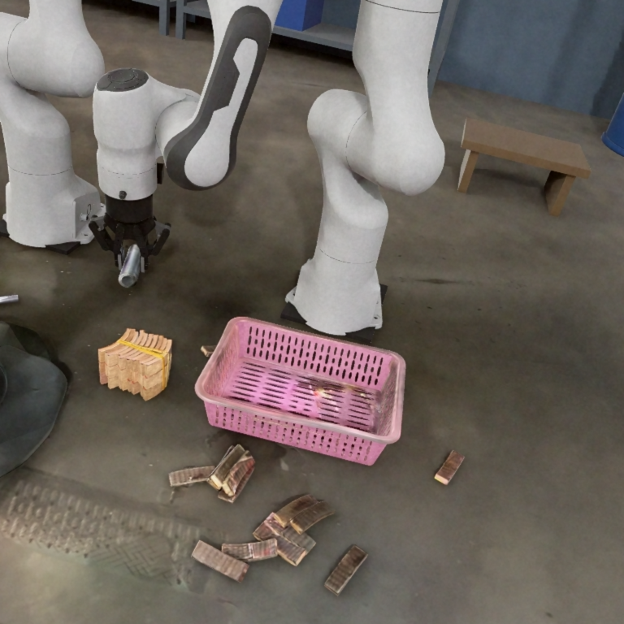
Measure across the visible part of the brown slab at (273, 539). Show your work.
Actual size ≈ 6.2 cm
Edge pixels: (257, 528), (301, 559)
Apparent size = √((301 - 257)² + (559 - 528)²) = 54 px
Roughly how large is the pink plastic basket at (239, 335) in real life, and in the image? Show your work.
Actual size ≈ 28.3 cm
Edge pixels: (206, 364), (402, 413)
Apparent size = √((402 - 206)² + (413 - 364)²) = 202 px
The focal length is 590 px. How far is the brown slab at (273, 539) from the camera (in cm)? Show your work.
Distance = focal length × actual size / apparent size = 590 × 6.2 / 54 = 67.7 cm
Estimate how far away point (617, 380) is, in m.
1.095
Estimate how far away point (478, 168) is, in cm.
197.7
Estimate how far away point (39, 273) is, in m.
1.069
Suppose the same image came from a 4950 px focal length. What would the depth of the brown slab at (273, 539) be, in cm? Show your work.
Distance = focal length × actual size / apparent size = 4950 × 6.2 / 54 = 568.3 cm
